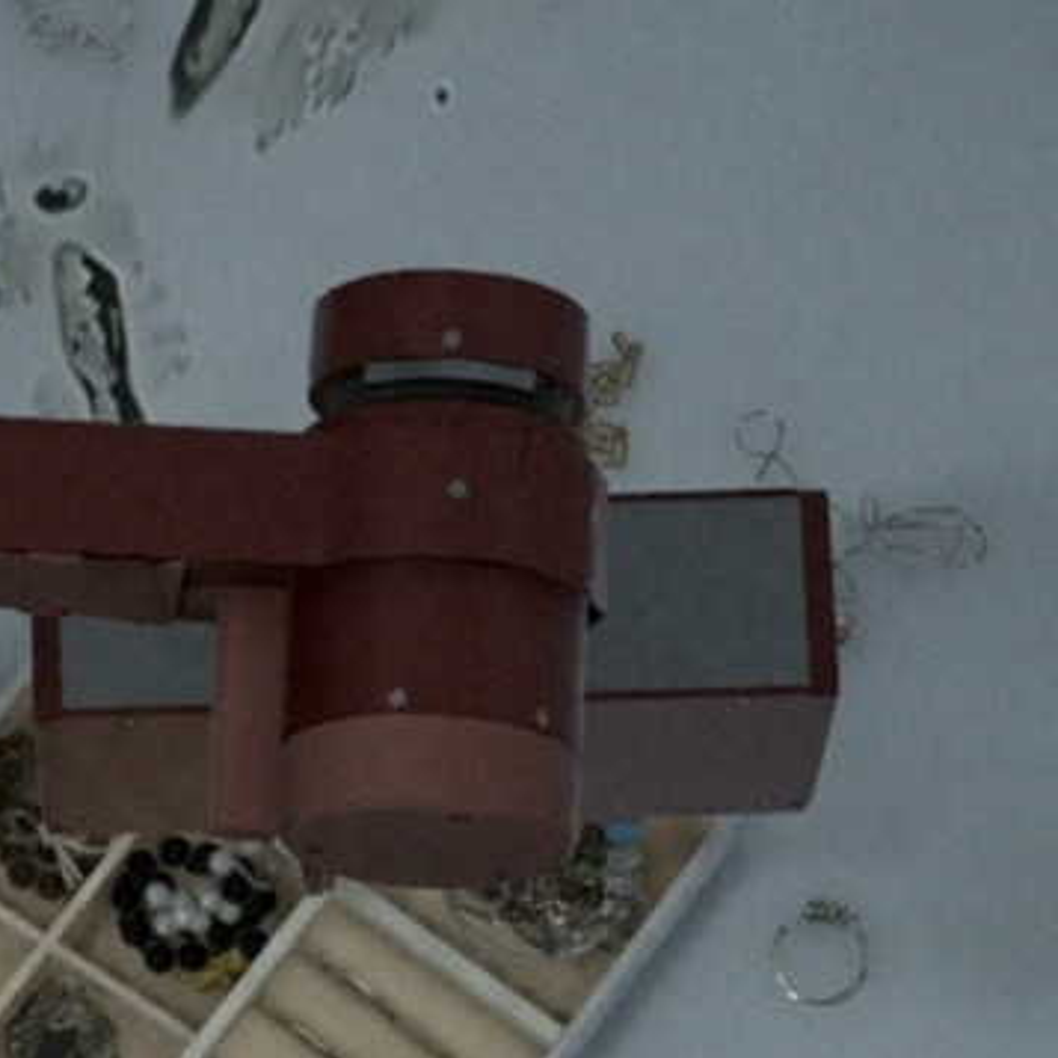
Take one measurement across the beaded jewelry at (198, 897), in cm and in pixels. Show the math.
Physical size: about 3.1 cm
Opposite edges: (160, 974), (222, 851)
Size in the image = sqrt((222 - 160)^2 + (974 - 851)^2) = 138 px
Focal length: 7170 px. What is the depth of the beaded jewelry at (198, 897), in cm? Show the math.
Distance from the camera = focal length * physical size / size in the image = 7170 * 3.1 / 138 = 161.1 cm
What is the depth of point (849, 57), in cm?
170.1
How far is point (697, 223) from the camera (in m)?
1.689
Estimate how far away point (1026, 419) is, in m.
1.676
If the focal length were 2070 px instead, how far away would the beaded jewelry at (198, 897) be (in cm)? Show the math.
Distance from the camera = focal length * physical size / size in the image = 2070 * 3.1 / 138 = 46.5 cm
